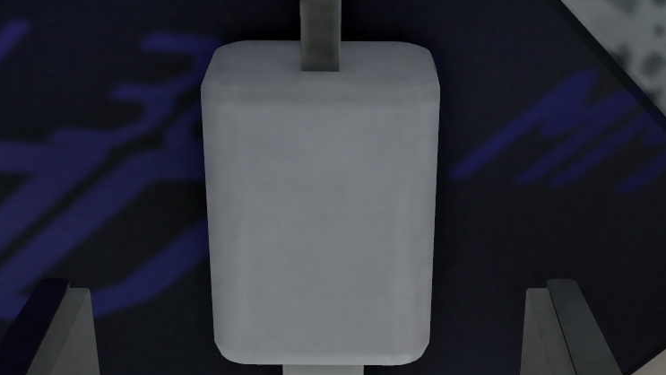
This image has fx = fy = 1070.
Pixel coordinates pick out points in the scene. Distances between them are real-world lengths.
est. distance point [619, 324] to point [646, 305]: 7 millimetres.
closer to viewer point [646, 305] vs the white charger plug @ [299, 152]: The white charger plug @ [299, 152].
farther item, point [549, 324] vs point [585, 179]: Point [585, 179].
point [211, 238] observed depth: 185 millimetres.
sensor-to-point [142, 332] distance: 222 millimetres.
